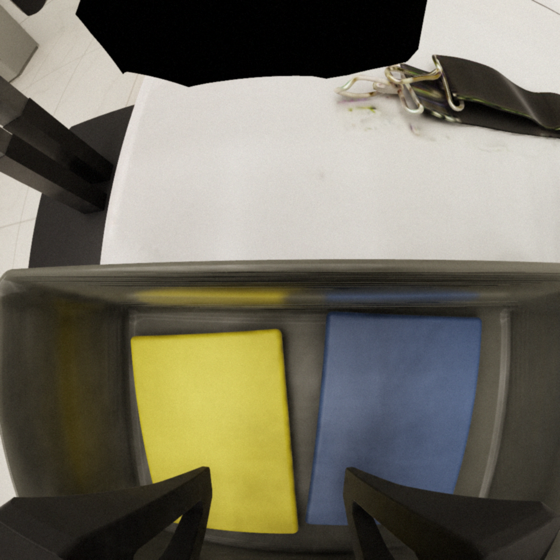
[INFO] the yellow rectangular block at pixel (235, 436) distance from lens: 108 millimeters
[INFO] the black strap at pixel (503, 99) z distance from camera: 111 millimeters
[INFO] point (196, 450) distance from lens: 109 millimeters
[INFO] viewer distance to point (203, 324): 122 millimeters
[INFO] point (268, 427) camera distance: 107 millimeters
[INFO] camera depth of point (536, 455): 71 millimeters
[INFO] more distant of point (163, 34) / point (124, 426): point (124, 426)
